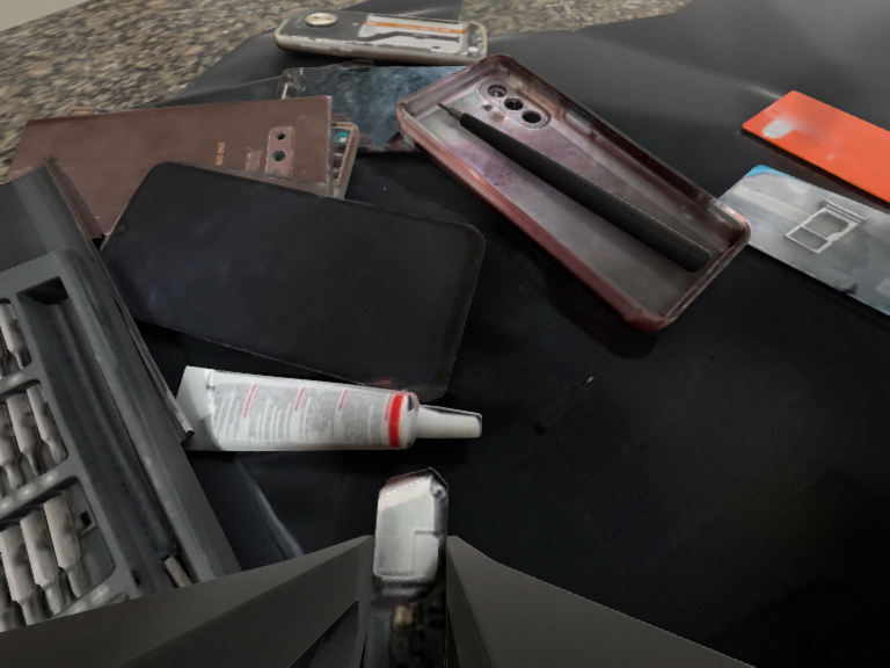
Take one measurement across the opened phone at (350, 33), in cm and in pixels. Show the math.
True span ≈ 14.8 cm
Edges: (277, 27), (486, 46)
Apparent span = sqrt((486 - 277)^2 + (46 - 27)^2) = 210 px
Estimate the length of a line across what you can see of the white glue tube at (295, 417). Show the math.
True span ≈ 2.4 cm
Edges: (293, 450), (299, 379)
Apparent span = sqrt((299 - 293)^2 + (450 - 379)^2) = 71 px
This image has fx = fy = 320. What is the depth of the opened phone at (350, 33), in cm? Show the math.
Depth = focal length * true span / apparent span = 320 * 14.8 / 210 = 22.6 cm
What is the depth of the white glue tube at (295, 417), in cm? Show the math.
Depth = focal length * true span / apparent span = 320 * 2.4 / 71 = 10.8 cm
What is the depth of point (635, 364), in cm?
13.3
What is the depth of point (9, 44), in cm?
28.5
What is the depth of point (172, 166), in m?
0.150
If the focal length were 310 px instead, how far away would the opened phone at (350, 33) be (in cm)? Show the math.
Depth = focal length * true span / apparent span = 310 * 14.8 / 210 = 21.8 cm
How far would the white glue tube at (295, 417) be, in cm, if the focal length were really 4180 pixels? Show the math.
Depth = focal length * true span / apparent span = 4180 * 2.4 / 71 = 141.3 cm
